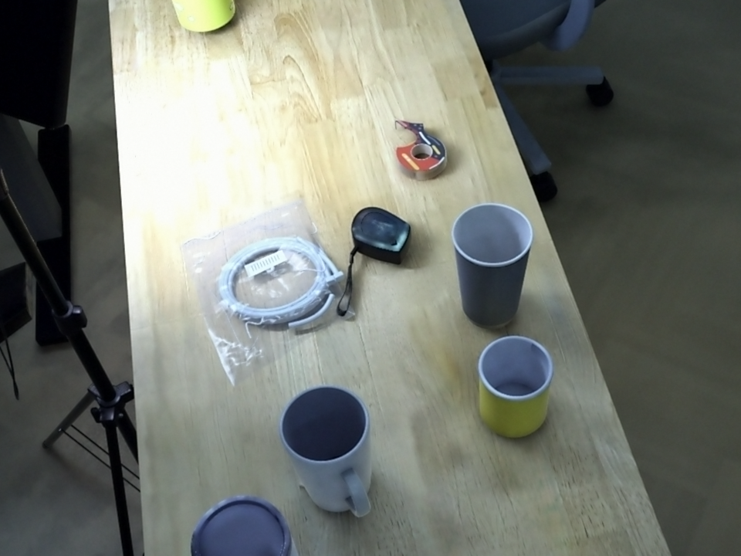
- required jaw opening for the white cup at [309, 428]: 8.4 centimetres
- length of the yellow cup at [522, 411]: 10.8 centimetres
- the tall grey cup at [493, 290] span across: 7.6 centimetres
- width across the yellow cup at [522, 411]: 7.4 centimetres
